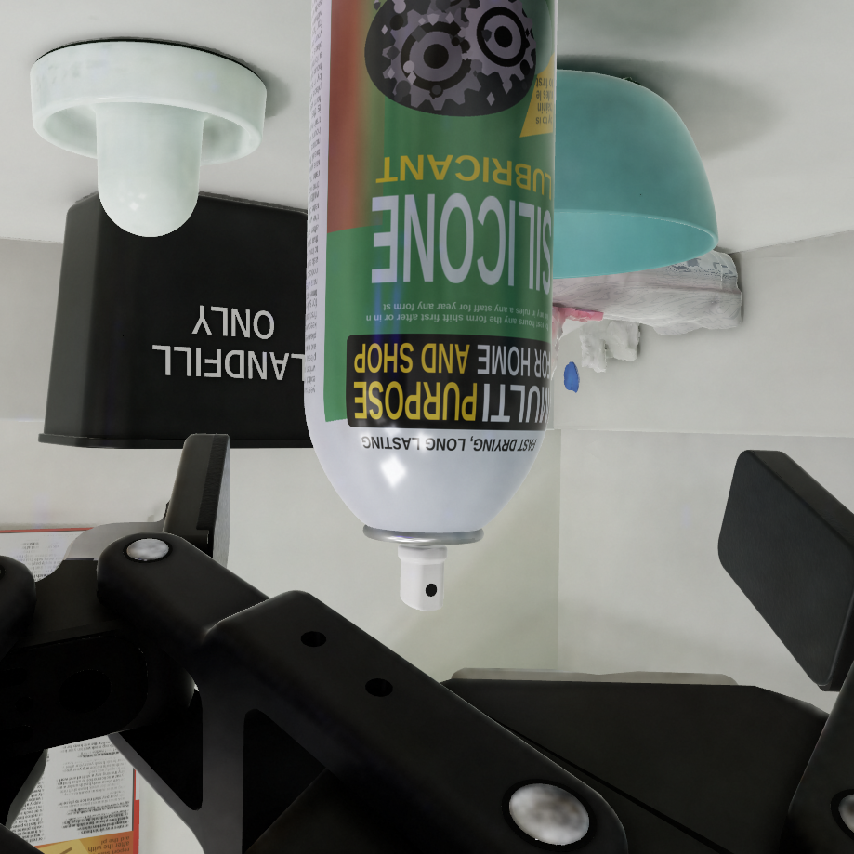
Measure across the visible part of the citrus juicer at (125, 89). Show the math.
True size ≈ 7.2 cm
Opposite edges: (77, 42), (202, 165)
Size in the image = √((202 - 77)² + (165 - 42)²) = 175 px
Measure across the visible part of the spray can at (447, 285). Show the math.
True size ≈ 6.2 cm
Opposite edges: (306, 283), (552, 287)
Size in the image = √((552 - 306)² + (287 - 283)²) = 246 px
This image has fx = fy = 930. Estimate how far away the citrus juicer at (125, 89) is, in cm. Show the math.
Distance from the camera = focal length · true size / size in the image = 930 · 7.2 / 175 = 38.3 cm
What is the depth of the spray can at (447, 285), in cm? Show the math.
Distance from the camera = focal length · true size / size in the image = 930 · 6.2 / 246 = 23.4 cm
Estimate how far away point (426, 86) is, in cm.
22.1
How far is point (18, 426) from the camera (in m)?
0.784
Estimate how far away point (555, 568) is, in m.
1.002
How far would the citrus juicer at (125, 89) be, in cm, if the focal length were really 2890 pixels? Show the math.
Distance from the camera = focal length · true size / size in the image = 2890 · 7.2 / 175 = 118.9 cm
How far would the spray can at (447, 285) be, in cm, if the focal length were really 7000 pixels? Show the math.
Distance from the camera = focal length · true size / size in the image = 7000 · 6.2 / 246 = 176.4 cm
